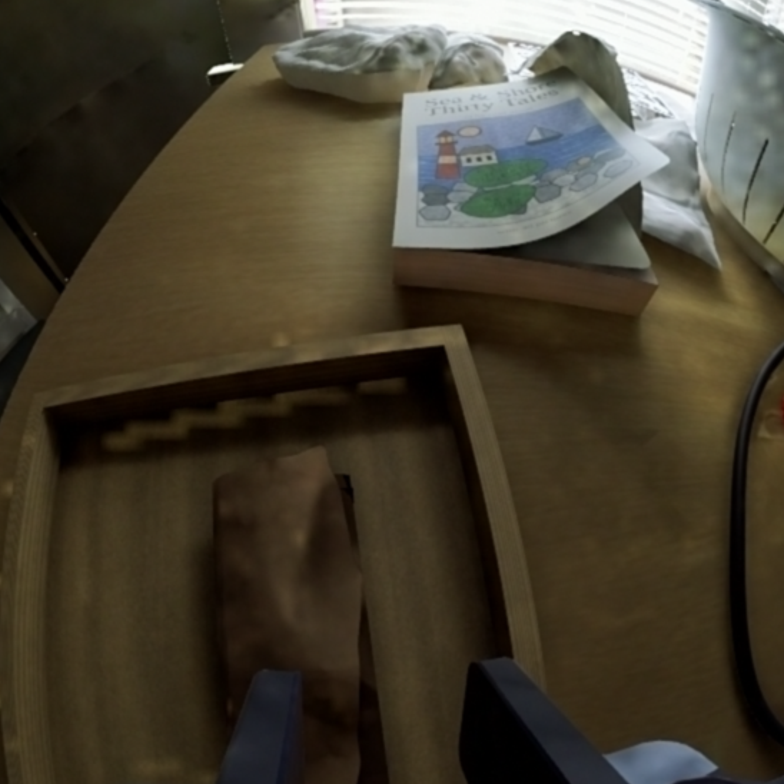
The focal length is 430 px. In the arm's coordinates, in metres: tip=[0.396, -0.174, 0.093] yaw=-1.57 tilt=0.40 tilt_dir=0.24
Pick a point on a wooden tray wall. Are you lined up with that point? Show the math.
Wooden tray wall: at (211, 385)
Spot straight below the gripper: (381, 678)
Offset right in the picture ≈ -0.056 m
Offset up in the picture ≈ 0.094 m
Picture right, in the arm's axes = (cos(yaw), sin(yaw)) = (cos(-1.57), sin(-1.57)) = (0.001, -1.000)
Picture up, in the arm's axes = (-sin(yaw), cos(yaw)) = (1.000, 0.001)
Move = offset right × picture right + offset up × picture up = -0.056 × (0.001, -1.000) + 0.094 × (1.000, 0.001) = (0.094, 0.056) m
Target = tip + move = (0.396, -0.174) + (0.094, 0.056) = (0.490, -0.118) m
Distance to move = √(0.094² + 0.056²) = 0.109 m
Lined up (within 0.02 m)? 0.109 ≥ 0.02, so no
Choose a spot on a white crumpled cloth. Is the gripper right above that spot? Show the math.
White crumpled cloth: at (467, 57)
Spot straight below the gripper: (381, 678)
Offset right in the picture ≈ 0.104 m
Offset up in the picture ≈ 0.418 m
Picture right, in the arm's axes = (cos(yaw), sin(yaw)) = (cos(-1.57), sin(-1.57)) = (0.001, -1.000)
Picture up, in the arm's axes = (-sin(yaw), cos(yaw)) = (1.000, 0.001)
Move = offset right × picture right + offset up × picture up = 0.104 × (0.001, -1.000) + 0.418 × (1.000, 0.001) = (0.418, -0.104) m
Target = tip + move = (0.396, -0.174) + (0.418, -0.104) = (0.814, -0.278) m
Distance to move = √(0.418² + (-0.104)²) = 0.431 m
Lined up (within 0.02 m)? 0.431 ≥ 0.02, so no
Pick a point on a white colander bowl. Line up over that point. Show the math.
White colander bowl: at (714, 128)
Spot straight below the gripper: (381, 678)
Offset right in the picture ≈ 0.239 m
Offset up in the picture ≈ 0.254 m
Picture right, in the arm's axes = (cos(yaw), sin(yaw)) = (cos(-1.57), sin(-1.57)) = (0.001, -1.000)
Picture up, in the arm's axes = (-sin(yaw), cos(yaw)) = (1.000, 0.001)
Move = offset right × picture right + offset up × picture up = 0.239 × (0.001, -1.000) + 0.254 × (1.000, 0.001) = (0.254, -0.239) m
Target = tip + move = (0.396, -0.174) + (0.254, -0.239) = (0.650, -0.413) m
Distance to move = √(0.254² + (-0.239)²) = 0.349 m
Lined up to begin with (within 0.02 m)? 0.349 ≥ 0.02, so no
